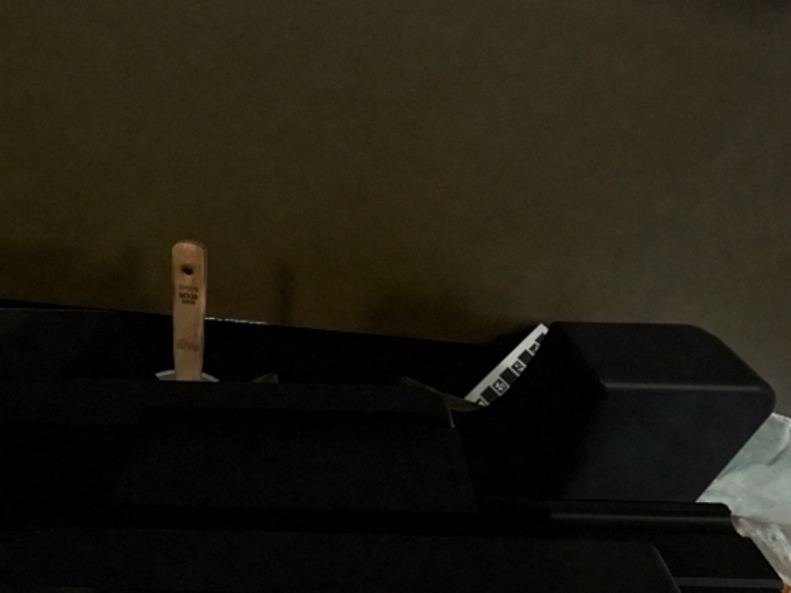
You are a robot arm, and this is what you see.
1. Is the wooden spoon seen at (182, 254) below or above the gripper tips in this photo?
Above
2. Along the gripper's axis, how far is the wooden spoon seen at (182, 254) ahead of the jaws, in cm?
11.8 cm
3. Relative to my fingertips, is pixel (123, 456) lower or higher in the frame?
Lower
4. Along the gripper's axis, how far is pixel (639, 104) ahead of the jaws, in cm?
28.1 cm
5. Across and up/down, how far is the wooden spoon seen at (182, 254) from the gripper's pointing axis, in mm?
105 mm left; 18 mm down
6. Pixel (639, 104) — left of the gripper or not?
No
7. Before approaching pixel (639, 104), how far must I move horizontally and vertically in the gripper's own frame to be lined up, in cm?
26.6 cm right; 4.3 cm up
